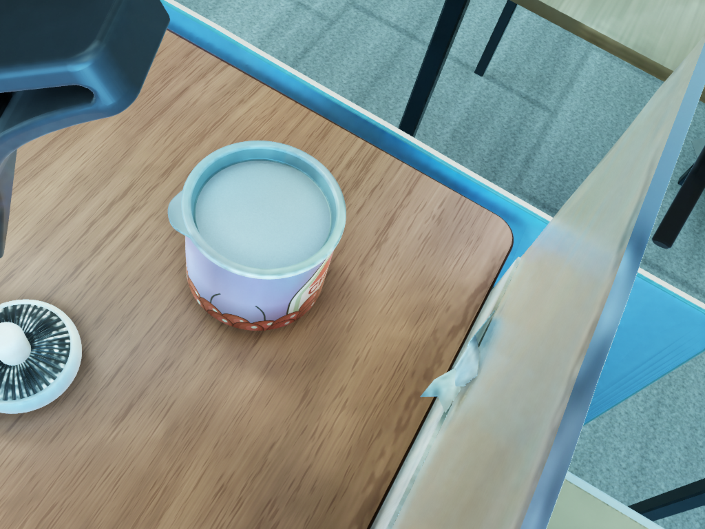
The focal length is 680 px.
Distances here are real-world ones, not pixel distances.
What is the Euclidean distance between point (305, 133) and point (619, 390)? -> About 26.0 centimeters.
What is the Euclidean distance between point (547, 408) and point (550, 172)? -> About 127.8 centimeters.
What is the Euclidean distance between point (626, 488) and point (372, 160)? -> About 89.1 centimeters.
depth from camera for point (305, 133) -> About 36.8 centimeters.
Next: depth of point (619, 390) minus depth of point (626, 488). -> About -60.9 centimeters.
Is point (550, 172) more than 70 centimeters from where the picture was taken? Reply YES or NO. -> YES.
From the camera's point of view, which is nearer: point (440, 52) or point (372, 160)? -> Point (372, 160).
